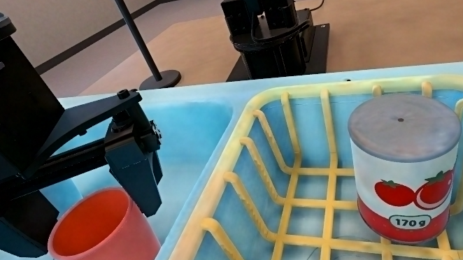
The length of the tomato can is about 2.8 in.
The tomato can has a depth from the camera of 4.6 in.
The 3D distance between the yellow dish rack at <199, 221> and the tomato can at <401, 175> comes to 3.3 in.
